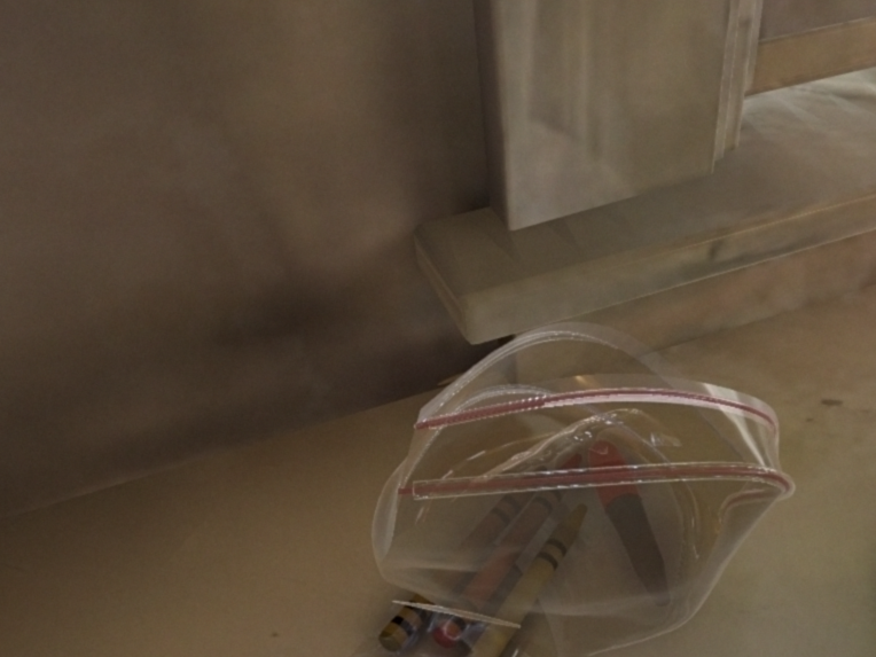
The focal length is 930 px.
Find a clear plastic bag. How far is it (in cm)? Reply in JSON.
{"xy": [652, 468], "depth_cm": 19.7}
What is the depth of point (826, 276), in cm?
39.3
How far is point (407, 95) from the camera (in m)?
0.290
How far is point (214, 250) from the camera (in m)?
0.296
